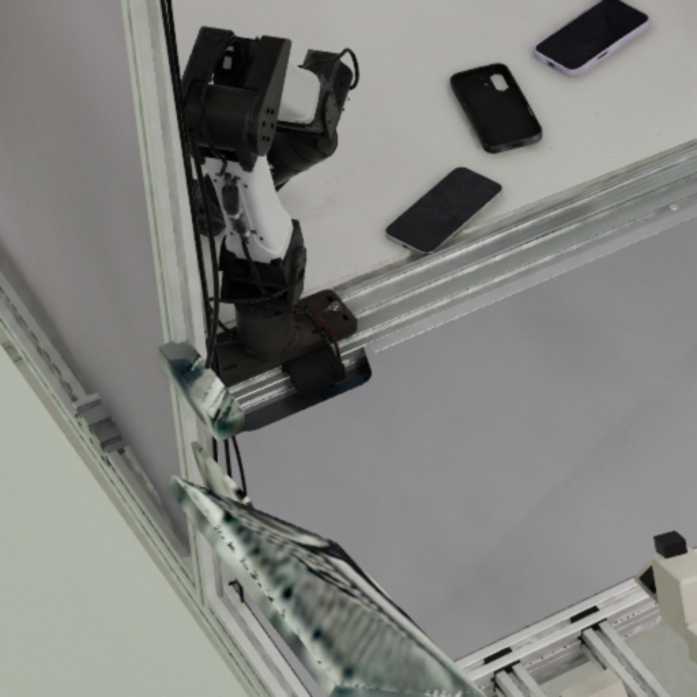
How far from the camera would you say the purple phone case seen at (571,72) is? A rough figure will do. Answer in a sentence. The distance between the lens and the purple phone case seen at (571,72) is 3.3 m.
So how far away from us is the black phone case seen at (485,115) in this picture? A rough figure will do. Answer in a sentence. In camera coordinates, the black phone case seen at (485,115) has a depth of 3.2 m.
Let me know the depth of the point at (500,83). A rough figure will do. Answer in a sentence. From where the picture was taken, the point at (500,83) is about 3.3 m away.
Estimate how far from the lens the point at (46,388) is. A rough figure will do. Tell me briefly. The camera depth at the point at (46,388) is 3.0 m.
